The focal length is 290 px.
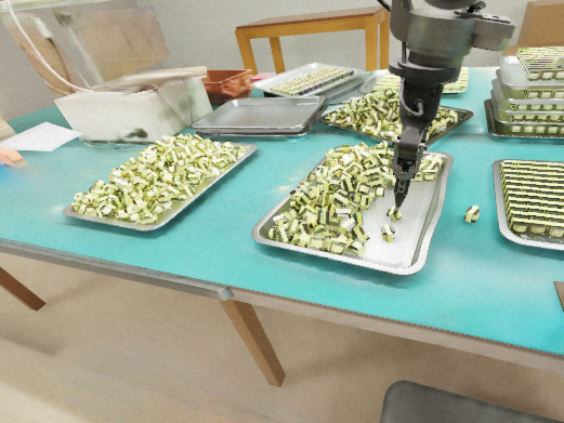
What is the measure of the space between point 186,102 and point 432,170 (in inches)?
34.39

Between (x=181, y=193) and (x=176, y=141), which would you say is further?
(x=176, y=141)

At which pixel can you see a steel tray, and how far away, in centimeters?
(501,215), 40.5 centimeters

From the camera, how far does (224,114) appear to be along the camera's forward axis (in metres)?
1.103

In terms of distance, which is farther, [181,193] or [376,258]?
[181,193]

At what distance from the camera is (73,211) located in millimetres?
710

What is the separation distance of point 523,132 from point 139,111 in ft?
3.441

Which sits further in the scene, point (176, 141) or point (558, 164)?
point (176, 141)

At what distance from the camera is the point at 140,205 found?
25.05 inches

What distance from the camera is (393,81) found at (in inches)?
43.15

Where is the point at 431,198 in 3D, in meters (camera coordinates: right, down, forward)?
(0.283, -0.023, 0.502)

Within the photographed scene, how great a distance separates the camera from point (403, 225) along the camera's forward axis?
0.456 m

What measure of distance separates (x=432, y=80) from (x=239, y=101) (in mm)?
938

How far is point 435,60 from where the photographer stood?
0.300m

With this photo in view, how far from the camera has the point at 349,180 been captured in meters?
0.480

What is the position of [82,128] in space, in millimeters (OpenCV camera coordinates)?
(-614, -257, 1100)

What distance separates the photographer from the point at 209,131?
975 mm

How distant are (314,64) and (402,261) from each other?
4.060 feet
